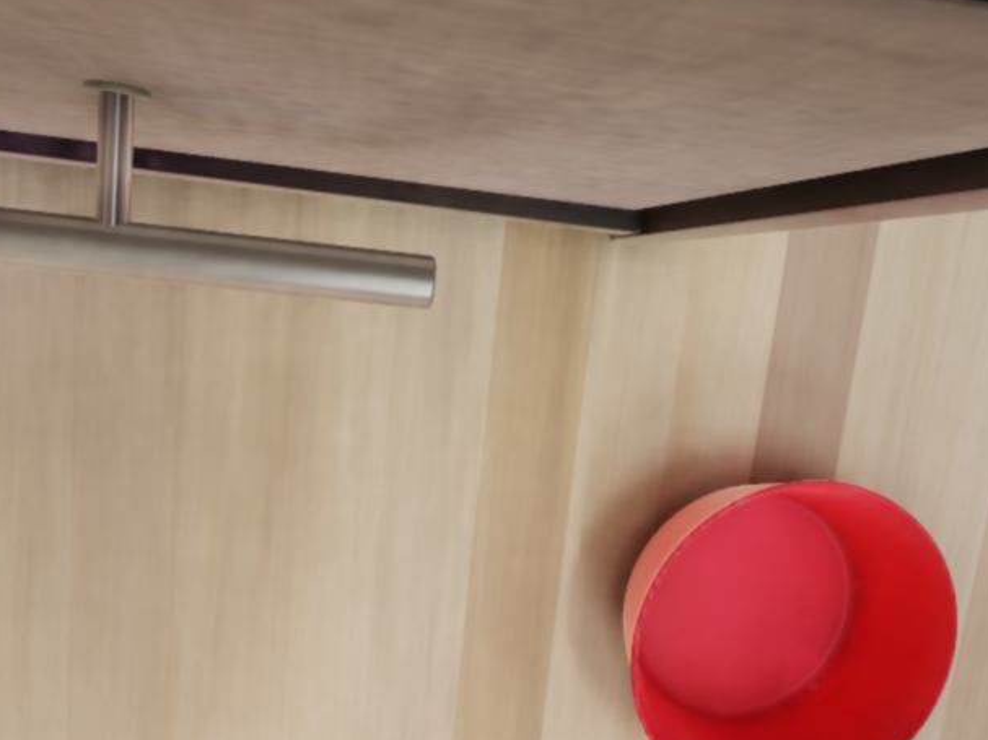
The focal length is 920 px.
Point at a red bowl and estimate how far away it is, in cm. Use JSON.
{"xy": [800, 613], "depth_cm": 35.9}
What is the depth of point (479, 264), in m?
0.315
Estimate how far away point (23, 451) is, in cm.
30.4
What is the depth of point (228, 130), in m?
0.197
